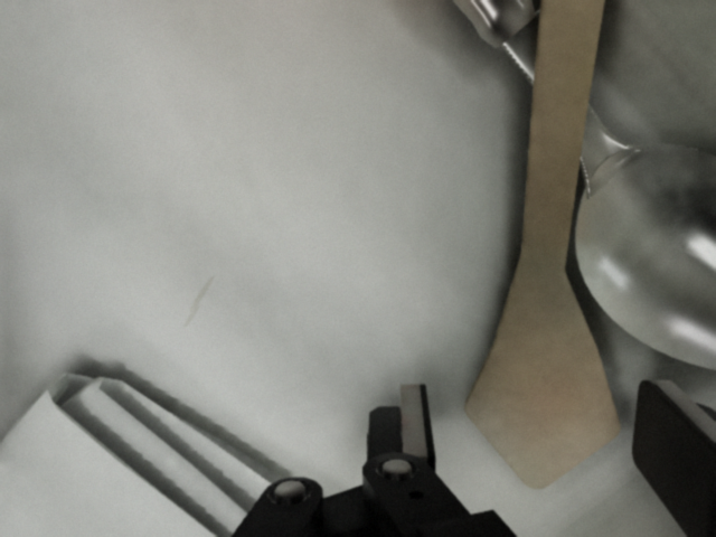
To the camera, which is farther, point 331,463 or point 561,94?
point 331,463

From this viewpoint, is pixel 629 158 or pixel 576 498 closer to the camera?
pixel 629 158

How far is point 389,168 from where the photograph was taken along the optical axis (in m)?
0.152

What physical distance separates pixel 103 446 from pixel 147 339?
0.027 m

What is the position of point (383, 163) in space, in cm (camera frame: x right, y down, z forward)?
(0.6, -2.3, 15.2)

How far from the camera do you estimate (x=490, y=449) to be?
0.175 m

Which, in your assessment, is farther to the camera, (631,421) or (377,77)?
(631,421)

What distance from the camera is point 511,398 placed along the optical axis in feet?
0.547

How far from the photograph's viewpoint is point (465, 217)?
0.155m

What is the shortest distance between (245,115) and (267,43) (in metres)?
0.016

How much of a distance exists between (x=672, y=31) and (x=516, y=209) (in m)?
0.047

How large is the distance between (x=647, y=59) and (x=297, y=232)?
82 millimetres

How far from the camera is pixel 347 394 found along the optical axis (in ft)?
0.562

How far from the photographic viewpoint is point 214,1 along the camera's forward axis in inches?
5.57

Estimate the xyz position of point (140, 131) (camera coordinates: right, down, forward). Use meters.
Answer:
(-0.047, -0.030, 0.151)

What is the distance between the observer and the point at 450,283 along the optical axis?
16.1cm

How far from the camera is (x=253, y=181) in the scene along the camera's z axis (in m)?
0.154
